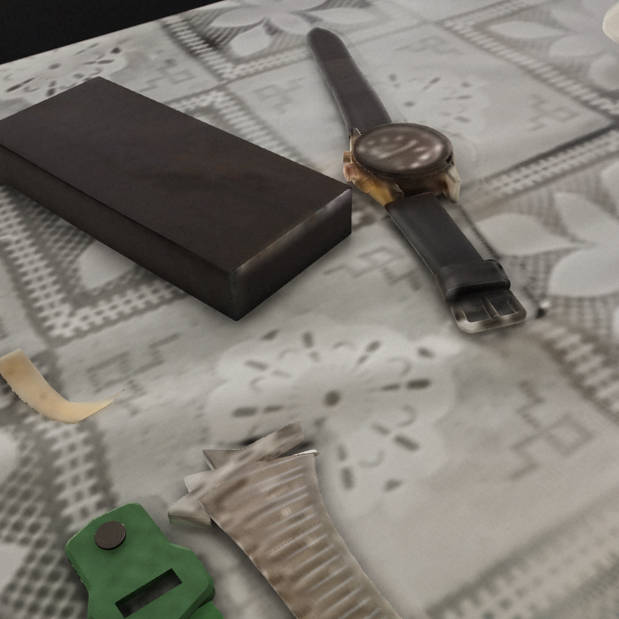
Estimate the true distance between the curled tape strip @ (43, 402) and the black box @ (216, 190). 101mm
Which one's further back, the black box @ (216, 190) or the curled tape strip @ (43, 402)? the black box
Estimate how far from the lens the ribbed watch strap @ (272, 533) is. 204mm
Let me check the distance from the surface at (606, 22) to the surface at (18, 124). 280mm
